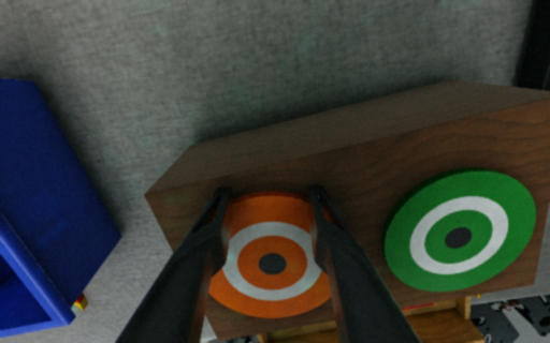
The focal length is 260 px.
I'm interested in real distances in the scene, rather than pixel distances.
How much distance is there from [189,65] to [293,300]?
0.127 metres

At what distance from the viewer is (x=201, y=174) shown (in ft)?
0.331

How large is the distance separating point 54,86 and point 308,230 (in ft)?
0.523

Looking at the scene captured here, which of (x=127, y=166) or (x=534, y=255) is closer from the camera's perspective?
(x=534, y=255)

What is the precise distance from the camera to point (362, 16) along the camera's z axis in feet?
0.434

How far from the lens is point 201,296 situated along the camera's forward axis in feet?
0.209

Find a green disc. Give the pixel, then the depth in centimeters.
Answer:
[490, 228], 9.9 centimeters

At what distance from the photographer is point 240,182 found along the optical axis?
3.72 inches

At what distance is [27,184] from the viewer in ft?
0.407

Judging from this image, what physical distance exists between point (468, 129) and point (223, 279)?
0.105 metres

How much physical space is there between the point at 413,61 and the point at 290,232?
0.369 ft

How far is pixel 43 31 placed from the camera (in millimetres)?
138

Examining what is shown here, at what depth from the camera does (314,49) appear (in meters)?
0.137

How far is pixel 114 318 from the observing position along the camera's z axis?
220 mm

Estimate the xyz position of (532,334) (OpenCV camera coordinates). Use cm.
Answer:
(69.1, 44.0, 70.8)

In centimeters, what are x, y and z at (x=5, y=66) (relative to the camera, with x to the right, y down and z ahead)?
(-14.7, -5.7, 14.4)

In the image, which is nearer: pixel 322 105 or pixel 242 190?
pixel 242 190

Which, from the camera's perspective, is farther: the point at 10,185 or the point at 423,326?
the point at 423,326
